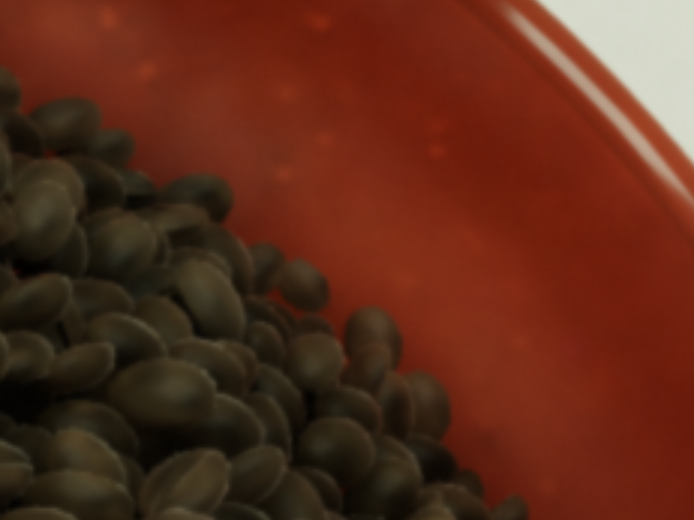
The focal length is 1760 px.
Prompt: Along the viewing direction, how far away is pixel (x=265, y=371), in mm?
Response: 195 mm

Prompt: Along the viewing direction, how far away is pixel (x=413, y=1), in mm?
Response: 212 mm

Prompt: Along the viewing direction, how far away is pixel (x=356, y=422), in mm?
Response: 201 mm

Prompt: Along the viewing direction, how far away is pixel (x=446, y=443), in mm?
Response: 217 mm

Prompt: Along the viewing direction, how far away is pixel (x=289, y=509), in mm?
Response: 177 mm

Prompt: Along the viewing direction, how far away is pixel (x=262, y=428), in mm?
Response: 186 mm

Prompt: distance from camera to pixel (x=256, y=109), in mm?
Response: 217 mm

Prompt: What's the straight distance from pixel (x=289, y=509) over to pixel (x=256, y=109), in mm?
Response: 59 mm

